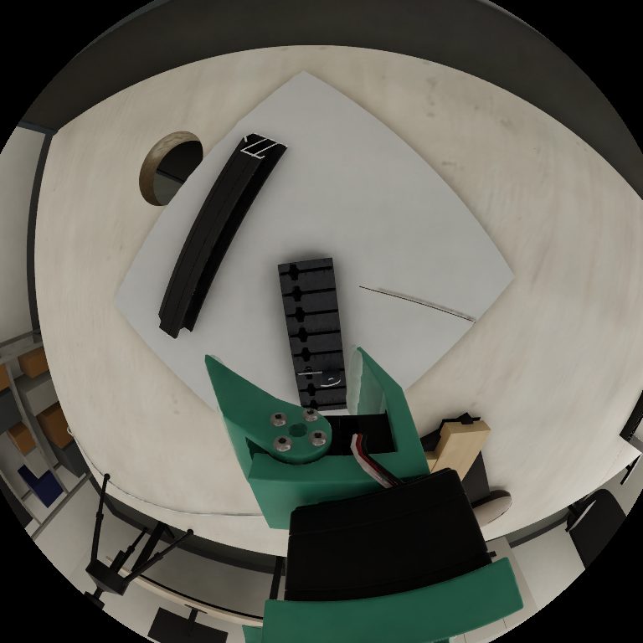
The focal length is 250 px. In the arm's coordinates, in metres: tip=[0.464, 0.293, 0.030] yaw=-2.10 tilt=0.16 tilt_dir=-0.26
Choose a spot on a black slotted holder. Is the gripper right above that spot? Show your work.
Black slotted holder: at (316, 321)
Going straight down, the gripper lands at: (320, 345)
Error right in the picture: about -0.002 m
Error up in the picture: about 0.017 m
Picture right, in the arm's axes = (cos(yaw), sin(yaw)) = (cos(-2.10), sin(-2.10)) = (-0.505, -0.863)
Picture up, in the arm's axes = (-sin(yaw), cos(yaw)) = (0.863, -0.505)
Move = error right * picture right + error up * picture up = -0.002 * (-0.505, -0.863) + 0.017 * (0.863, -0.505) = (0.016, -0.007) m
Target = tip + move = (0.464, 0.293) + (0.016, -0.007) = (0.480, 0.286) m
Distance to move = sqrt(0.016^2 + (-0.007)^2) = 0.017 m
Lined up (within 0.02 m)? 0.017 < 0.02, so yes
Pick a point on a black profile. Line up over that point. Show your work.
Black profile: at (240, 184)
Going straight down, the gripper lands at: (320, 345)
Error right in the picture: about -0.053 m
Error up in the picture: about 0.114 m
Picture right, in the arm's axes = (cos(yaw), sin(yaw)) = (cos(-2.10), sin(-2.10)) = (-0.505, -0.863)
Picture up, in the arm's axes = (-sin(yaw), cos(yaw)) = (0.863, -0.505)
Move = error right * picture right + error up * picture up = -0.053 * (-0.505, -0.863) + 0.114 * (0.863, -0.505) = (0.125, -0.012) m
Target = tip + move = (0.464, 0.293) + (0.125, -0.012) = (0.589, 0.281) m
Distance to move = sqrt(0.125^2 + (-0.012)^2) = 0.126 m
Already lined up (within 0.02 m)? 0.126 >= 0.02, so no
